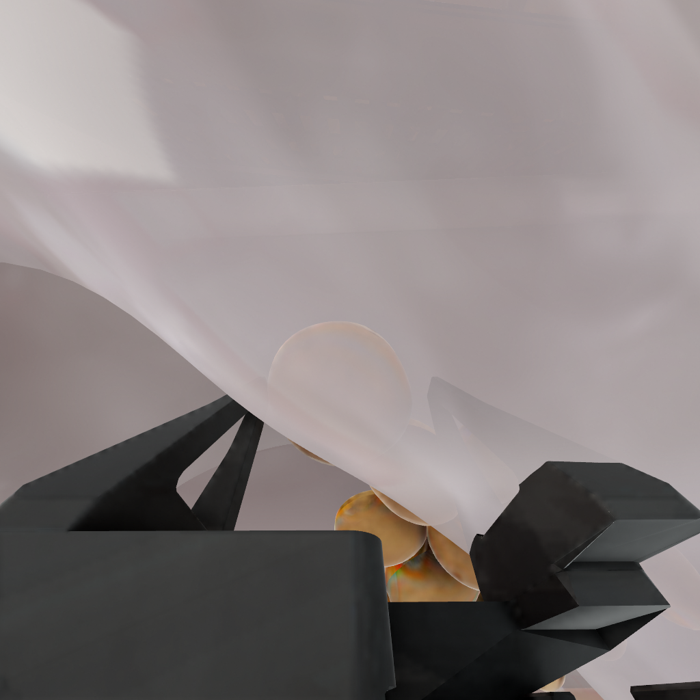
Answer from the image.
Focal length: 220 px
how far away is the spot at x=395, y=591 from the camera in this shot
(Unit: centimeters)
16.0 cm

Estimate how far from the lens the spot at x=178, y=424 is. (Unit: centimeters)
6.6 cm

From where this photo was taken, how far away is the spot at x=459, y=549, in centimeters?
12.7 cm

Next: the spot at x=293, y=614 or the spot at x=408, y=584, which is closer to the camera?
The spot at x=293, y=614

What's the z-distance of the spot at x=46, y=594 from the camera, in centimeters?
3.2 cm

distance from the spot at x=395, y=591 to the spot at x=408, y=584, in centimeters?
1.5 cm

